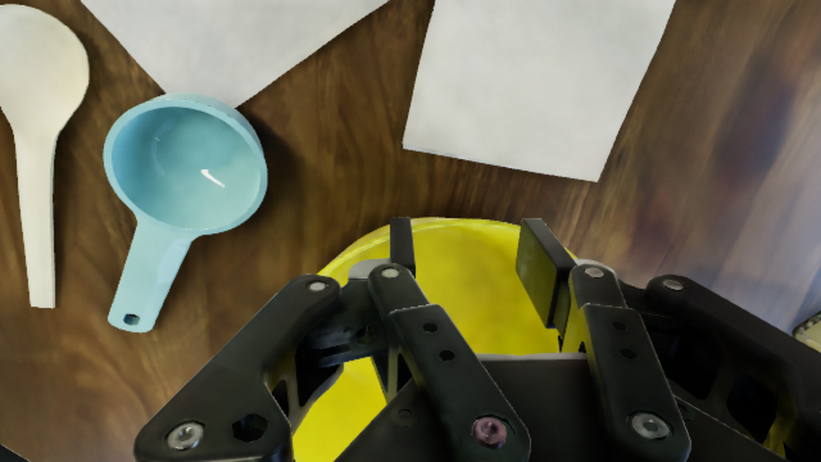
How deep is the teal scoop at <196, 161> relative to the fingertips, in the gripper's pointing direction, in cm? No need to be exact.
roughly 7 cm
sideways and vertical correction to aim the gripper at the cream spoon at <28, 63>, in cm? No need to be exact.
17 cm to the left, then 6 cm up
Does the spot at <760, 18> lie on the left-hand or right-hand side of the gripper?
right
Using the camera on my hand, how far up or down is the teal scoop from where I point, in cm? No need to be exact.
1 cm up
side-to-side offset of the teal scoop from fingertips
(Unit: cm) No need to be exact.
12 cm to the left
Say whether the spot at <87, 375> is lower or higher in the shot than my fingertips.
lower
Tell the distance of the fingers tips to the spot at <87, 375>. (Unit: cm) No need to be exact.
roughly 24 cm
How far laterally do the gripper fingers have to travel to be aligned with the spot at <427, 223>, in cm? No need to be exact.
1 cm to the left
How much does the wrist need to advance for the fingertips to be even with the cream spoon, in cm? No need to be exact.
roughly 6 cm
